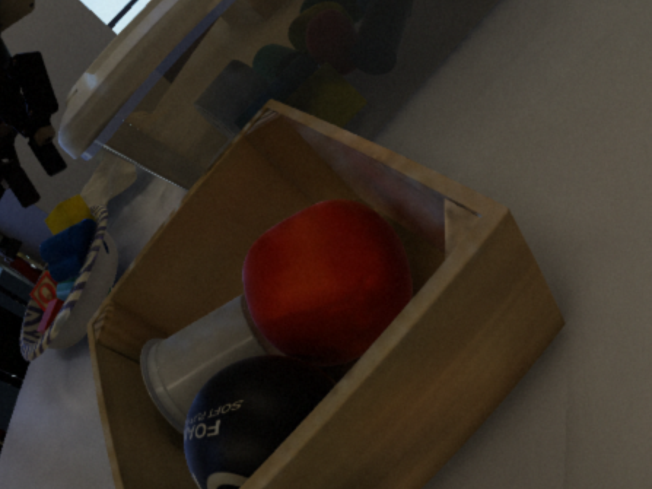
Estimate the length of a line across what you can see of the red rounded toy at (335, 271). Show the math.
True size: about 5.6 cm
Edge pixels: (267, 340), (386, 221)
Apparent size = sqrt((386 - 267)^2 + (340 - 221)^2) = 168 px
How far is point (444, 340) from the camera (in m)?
0.100
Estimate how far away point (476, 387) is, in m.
0.118
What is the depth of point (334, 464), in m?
0.100
